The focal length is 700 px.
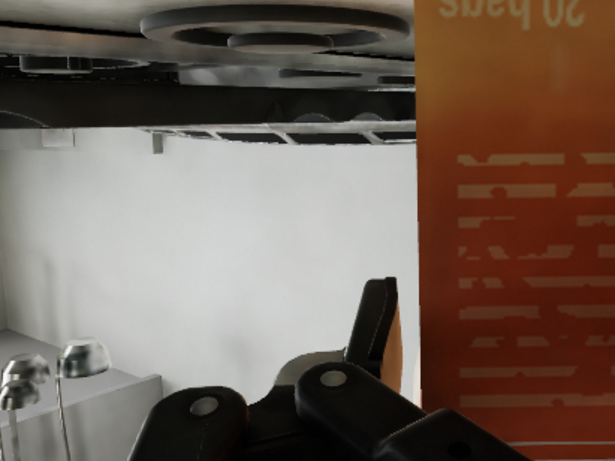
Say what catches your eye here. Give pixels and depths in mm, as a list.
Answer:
- ladle (69,361): 1128 mm

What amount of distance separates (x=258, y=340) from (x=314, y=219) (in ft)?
0.806

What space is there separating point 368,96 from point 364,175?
0.454 meters

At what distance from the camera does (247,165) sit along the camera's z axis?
1.095m

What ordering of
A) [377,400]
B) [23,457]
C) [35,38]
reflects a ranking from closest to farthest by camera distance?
[377,400]
[35,38]
[23,457]

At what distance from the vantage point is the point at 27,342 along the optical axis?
170.5 cm

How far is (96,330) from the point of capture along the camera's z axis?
1514 millimetres

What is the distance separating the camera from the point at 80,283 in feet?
5.040

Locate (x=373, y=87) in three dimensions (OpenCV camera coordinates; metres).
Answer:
(0.074, -0.156, 0.762)

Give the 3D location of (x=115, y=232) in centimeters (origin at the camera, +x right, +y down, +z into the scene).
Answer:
(-34.5, 0.3, 140.5)

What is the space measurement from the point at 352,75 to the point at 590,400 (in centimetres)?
50.4

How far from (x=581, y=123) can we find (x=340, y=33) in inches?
9.34

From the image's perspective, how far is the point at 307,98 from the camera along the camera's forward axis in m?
0.436

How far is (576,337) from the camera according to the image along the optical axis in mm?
126

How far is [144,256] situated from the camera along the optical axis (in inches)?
52.93

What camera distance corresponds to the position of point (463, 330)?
13.0 cm

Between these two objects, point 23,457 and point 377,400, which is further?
point 23,457
